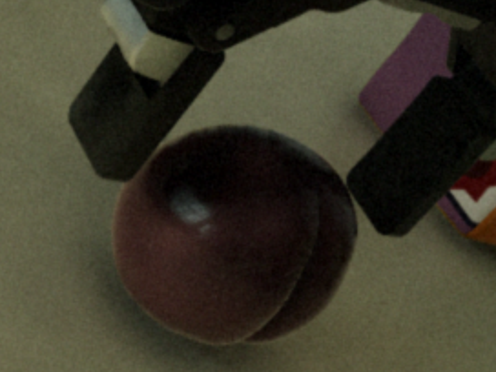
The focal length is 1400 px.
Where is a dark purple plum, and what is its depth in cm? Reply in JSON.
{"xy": [221, 196], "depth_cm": 30.1}
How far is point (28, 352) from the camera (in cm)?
29.2
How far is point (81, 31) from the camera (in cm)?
42.8
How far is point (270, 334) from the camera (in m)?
0.320
